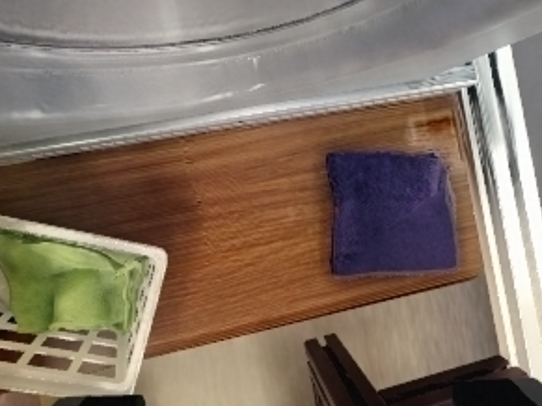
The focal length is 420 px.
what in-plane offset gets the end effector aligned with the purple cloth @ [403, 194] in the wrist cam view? Right: 9.8 cm / up: 2.4 cm
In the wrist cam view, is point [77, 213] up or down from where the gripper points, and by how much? Up: 1.2 cm
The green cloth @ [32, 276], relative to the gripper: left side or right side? Left
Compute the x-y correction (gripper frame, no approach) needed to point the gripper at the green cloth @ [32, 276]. Left: 19.1 cm / down: 3.3 cm
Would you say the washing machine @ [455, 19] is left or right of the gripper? Right
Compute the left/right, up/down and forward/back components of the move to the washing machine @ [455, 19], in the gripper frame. Right: 7.7 cm / up: 11.9 cm / forward: 11.4 cm
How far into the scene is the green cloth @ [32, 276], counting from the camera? 30.7 cm
